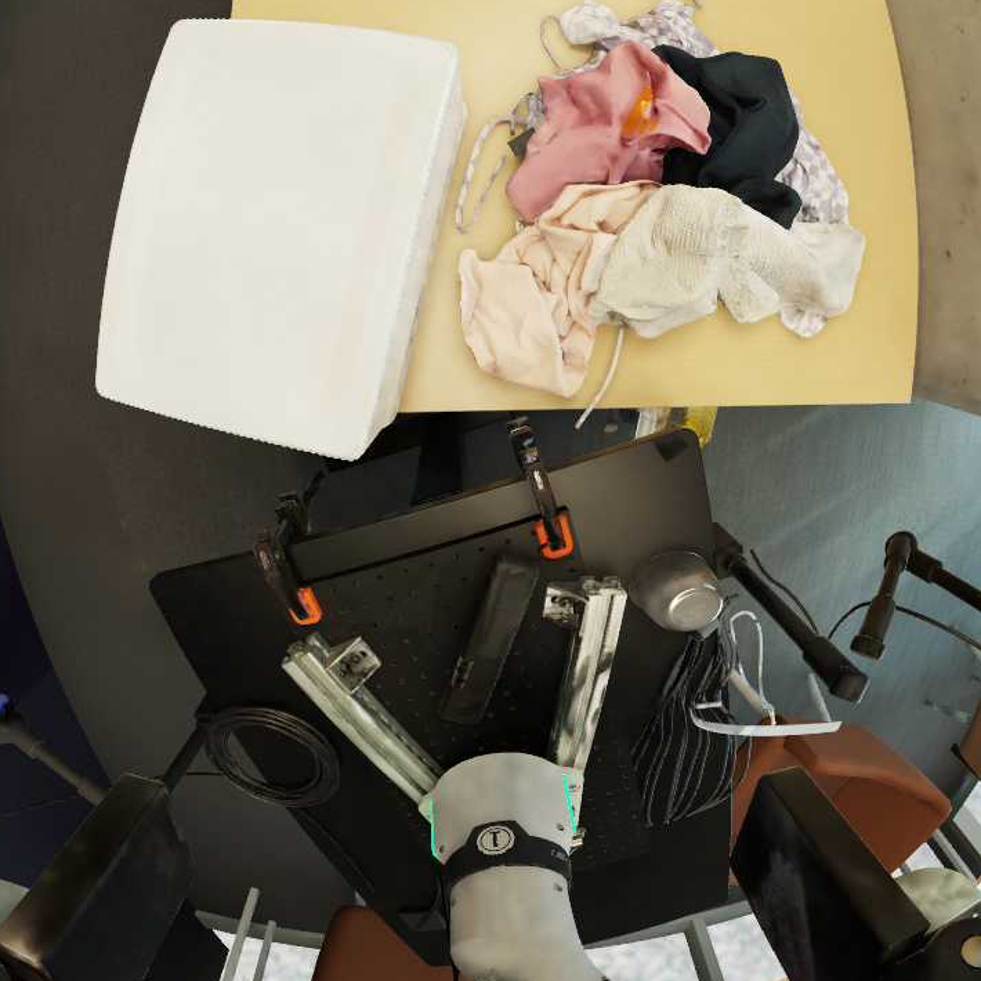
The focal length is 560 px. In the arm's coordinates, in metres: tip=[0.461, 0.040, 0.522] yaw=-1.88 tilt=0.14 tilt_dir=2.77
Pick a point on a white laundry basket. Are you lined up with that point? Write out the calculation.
White laundry basket: pixel (357, 148)
Spot straight below the gripper: (457, 366)
Offset right in the picture: about -0.082 m
Offset up in the picture: about 0.201 m
Picture right, in the arm's axes = (cos(yaw), sin(yaw)) = (cos(-1.88), sin(-1.88)) = (-0.304, -0.953)
Picture up, in the arm's axes = (-sin(yaw), cos(yaw)) = (0.953, -0.304)
Move = offset right * picture right + offset up * picture up = -0.082 * (-0.304, -0.953) + 0.201 * (0.953, -0.304) = (0.216, 0.017) m
Goal = tip + move = (0.461, 0.040) + (0.216, 0.017) = (0.677, 0.057) m
Distance to move = sqrt(0.216^2 + 0.017^2) = 0.217 m
Lined up (within 0.02 m)? 0.217 >= 0.02, so no
